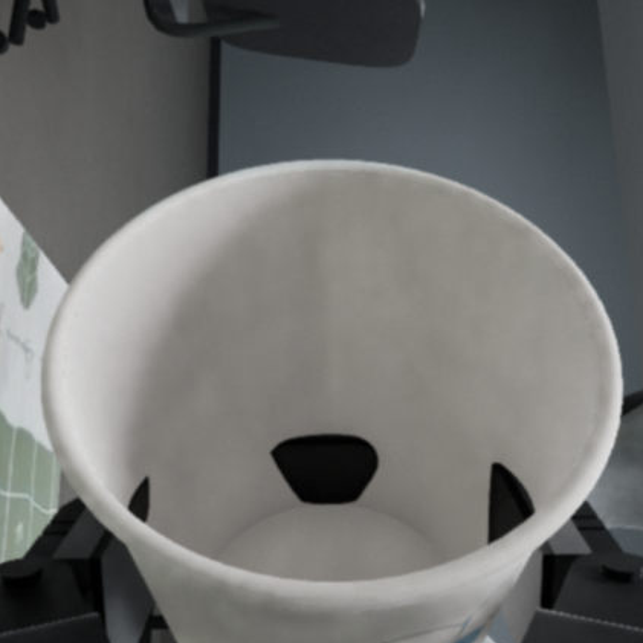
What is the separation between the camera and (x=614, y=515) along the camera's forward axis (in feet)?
1.474

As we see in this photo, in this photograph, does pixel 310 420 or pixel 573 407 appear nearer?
pixel 573 407

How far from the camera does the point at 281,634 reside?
101 millimetres

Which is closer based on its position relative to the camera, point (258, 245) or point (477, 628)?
point (477, 628)

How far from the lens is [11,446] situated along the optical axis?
2.157 feet

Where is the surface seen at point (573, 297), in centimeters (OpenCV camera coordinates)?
(3.4, -0.3, 12.1)

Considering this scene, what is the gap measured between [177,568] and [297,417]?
84 millimetres

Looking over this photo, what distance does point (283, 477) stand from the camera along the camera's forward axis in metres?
0.180

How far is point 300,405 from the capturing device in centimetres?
17.1

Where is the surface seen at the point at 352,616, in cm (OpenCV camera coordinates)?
(0.3, 3.1, 9.5)

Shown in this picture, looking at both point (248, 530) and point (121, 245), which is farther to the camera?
point (248, 530)

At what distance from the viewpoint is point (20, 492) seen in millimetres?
674

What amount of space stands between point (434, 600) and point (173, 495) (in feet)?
0.234

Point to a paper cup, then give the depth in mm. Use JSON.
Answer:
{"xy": [277, 330], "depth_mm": 159}

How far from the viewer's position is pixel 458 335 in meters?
0.149

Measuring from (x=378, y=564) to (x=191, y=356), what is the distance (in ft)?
0.192

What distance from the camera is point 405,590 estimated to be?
8.7 cm

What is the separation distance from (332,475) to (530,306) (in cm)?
6.5
